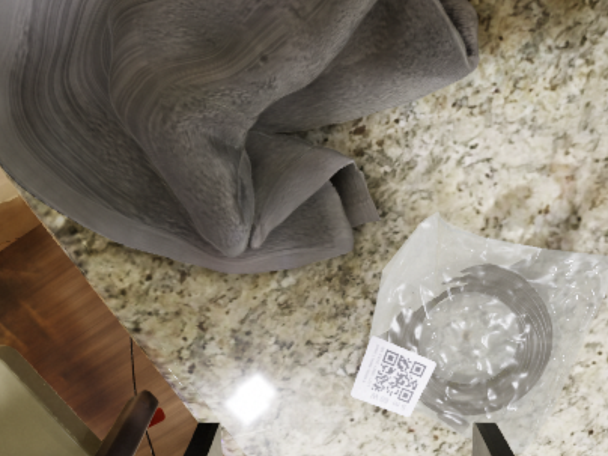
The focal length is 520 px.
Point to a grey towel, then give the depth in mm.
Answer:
(134, 128), 308 mm

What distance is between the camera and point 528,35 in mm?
371

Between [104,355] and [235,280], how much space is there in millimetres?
1069

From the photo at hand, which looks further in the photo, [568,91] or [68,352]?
[68,352]

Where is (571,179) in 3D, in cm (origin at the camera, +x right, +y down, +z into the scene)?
(20.5, -3.7, 38.7)

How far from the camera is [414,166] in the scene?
0.389 m

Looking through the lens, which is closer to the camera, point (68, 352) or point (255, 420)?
point (255, 420)

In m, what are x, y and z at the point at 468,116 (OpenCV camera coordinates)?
(0.123, -0.083, 0.382)

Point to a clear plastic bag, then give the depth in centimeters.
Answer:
(455,367), 39.7 centimeters

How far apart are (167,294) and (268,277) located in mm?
80

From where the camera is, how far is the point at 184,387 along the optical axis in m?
0.425

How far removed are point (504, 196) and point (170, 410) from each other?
1.196m

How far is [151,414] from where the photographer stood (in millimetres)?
470

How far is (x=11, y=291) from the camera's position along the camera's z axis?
1.313 meters

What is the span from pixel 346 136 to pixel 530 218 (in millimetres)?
156

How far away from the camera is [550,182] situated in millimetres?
388

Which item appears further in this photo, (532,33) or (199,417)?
(199,417)

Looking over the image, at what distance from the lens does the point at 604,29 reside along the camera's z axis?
1.210 ft

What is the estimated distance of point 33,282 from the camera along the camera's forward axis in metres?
1.308
